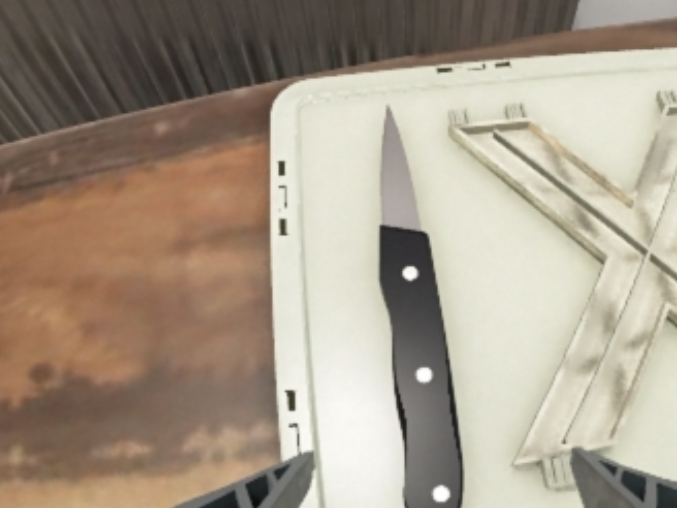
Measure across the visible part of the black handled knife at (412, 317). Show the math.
Physical size ≈ 1.9 cm
Edge pixels: (390, 320), (441, 315)
Size in pixels = √((441 − 390)² + (320 − 315)²) = 51 px
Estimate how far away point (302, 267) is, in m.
0.246
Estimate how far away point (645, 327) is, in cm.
22.8
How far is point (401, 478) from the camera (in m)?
0.201
